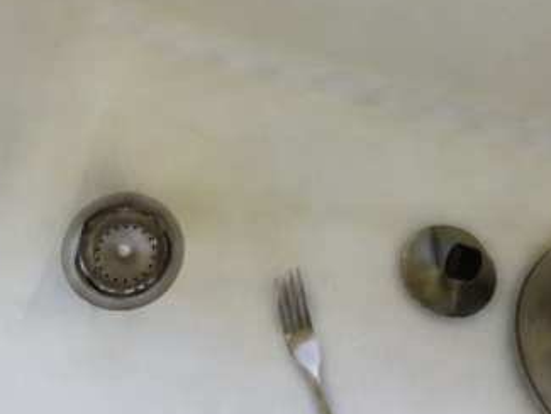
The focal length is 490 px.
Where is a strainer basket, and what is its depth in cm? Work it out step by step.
Location: (134, 240)
Edges: (80, 251), (167, 251)
Size in the image = 167 - 80 = 87 px
Physical size: about 7.6 cm
Depth = focal length * physical size / size in the image = 490 * 7.6 / 87 = 42.8 cm
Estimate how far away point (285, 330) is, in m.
0.394
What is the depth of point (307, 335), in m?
0.395
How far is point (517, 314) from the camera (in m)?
0.392
